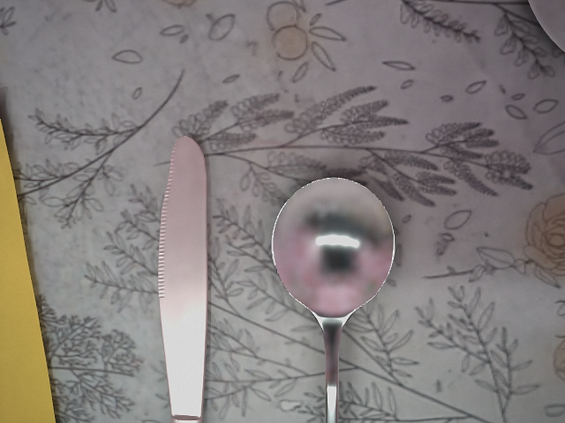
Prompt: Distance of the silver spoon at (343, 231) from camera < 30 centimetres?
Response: yes

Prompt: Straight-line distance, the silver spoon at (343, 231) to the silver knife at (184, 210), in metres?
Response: 0.051

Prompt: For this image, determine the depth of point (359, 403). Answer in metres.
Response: 0.161

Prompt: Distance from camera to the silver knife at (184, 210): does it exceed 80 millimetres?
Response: yes

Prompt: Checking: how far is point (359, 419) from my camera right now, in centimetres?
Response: 16.2

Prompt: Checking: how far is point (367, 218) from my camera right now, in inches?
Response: 5.7

